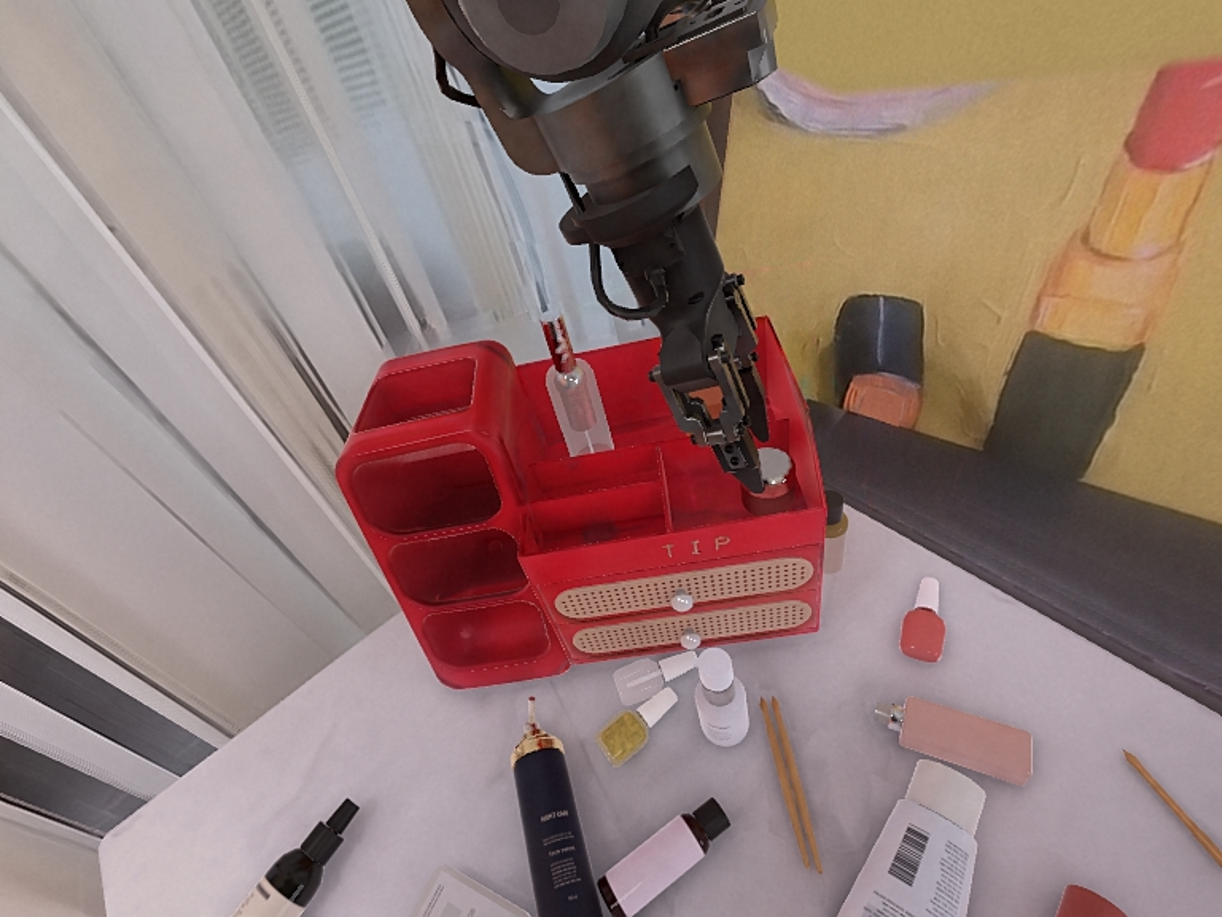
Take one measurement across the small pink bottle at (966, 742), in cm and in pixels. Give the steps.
True size: about 3.6 cm
Opposite edges: (959, 765), (975, 716)
Size in the image = sqrt((975 - 959)^2 + (765 - 716)^2) = 52 px
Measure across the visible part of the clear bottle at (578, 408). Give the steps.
True size: about 3.7 cm
Opposite edges: (557, 415), (601, 401)
Size in the image = sqrt((601 - 557)^2 + (415 - 401)^2) = 46 px
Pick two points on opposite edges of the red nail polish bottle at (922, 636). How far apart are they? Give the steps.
True size: about 4.3 cm
Opposite edges: (919, 660), (926, 608)
Size in the image = sqrt((926 - 919)^2 + (660 - 608)^2) = 52 px
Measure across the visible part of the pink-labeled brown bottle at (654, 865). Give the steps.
True size: about 7.9 cm
Opposite edges: (606, 904), (702, 827)
Size in the image = sqrt((702 - 606)^2 + (904 - 827)^2) = 123 px
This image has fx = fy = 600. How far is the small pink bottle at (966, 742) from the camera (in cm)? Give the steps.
Depth = focal length * true size / size in the image = 600 * 3.6 / 52 = 41.5 cm
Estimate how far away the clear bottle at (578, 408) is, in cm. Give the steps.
Depth = focal length * true size / size in the image = 600 * 3.7 / 46 = 48.3 cm
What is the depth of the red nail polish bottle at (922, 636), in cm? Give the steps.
Depth = focal length * true size / size in the image = 600 * 4.3 / 52 = 49.6 cm
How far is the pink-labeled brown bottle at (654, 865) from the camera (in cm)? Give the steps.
Depth = focal length * true size / size in the image = 600 * 7.9 / 123 = 38.5 cm
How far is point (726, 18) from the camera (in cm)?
22.2
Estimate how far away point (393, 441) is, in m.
0.426
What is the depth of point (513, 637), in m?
0.561
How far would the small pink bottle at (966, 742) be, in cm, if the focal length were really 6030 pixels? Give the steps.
Depth = focal length * true size / size in the image = 6030 * 3.6 / 52 = 417.5 cm
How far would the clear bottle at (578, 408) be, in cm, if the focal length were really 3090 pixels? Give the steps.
Depth = focal length * true size / size in the image = 3090 * 3.7 / 46 = 248.5 cm
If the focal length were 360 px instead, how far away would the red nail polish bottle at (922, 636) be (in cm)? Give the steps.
Depth = focal length * true size / size in the image = 360 * 4.3 / 52 = 29.8 cm
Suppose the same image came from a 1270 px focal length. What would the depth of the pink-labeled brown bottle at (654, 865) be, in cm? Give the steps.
Depth = focal length * true size / size in the image = 1270 * 7.9 / 123 = 81.6 cm
